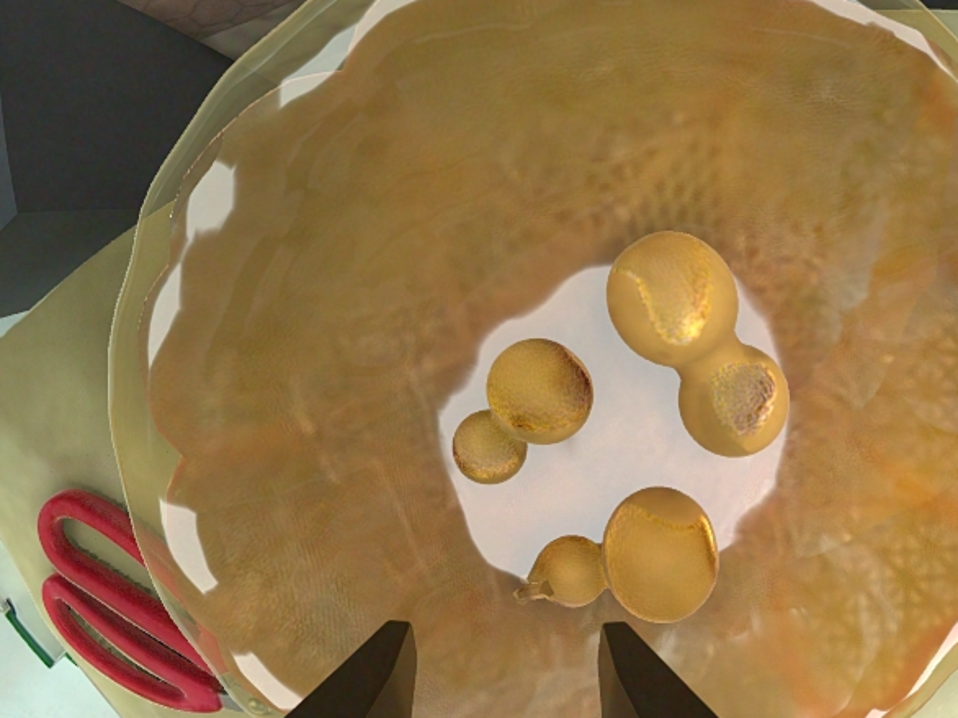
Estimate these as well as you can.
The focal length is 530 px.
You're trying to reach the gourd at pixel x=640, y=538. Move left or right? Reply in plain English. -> For alignment with the gourd at pixel x=640, y=538, the direction of travel is right.
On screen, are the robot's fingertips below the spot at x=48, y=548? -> Yes.
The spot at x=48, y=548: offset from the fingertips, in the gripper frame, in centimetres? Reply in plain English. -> The fingertips will meet the spot at x=48, y=548 after a gripper-frame move of 18.9 cm to the left, 3.2 cm down and 5.4 cm forward.
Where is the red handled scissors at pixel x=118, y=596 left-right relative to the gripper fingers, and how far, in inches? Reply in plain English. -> The left/right displacement of the red handled scissors at pixel x=118, y=596 relative to the tool tip is 6.0 in to the left.
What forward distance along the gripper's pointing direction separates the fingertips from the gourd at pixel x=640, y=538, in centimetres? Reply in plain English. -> Along where the gripper points, the separation between its tips and the gourd at pixel x=640, y=538 is 3.5 cm.
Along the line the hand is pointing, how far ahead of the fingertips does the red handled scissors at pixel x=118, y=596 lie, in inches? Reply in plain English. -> Moving straight along its axis, the tool tip reaches the level of the red handled scissors at pixel x=118, y=596 after 2.1 in.
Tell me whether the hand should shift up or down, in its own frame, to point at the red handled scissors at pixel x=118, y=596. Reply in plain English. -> For pointing at the red handled scissors at pixel x=118, y=596, the required vertical shift in the gripper frame is down.
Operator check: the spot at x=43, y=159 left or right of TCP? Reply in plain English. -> Relative to the end effector, the spot at x=43, y=159 falls on the left.
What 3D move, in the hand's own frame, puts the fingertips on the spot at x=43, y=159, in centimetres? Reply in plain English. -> In the end effector's own frame, reaching the spot at x=43, y=159 takes a move of 18.6 cm to the left, 12.0 cm up and 8.8 cm forward.
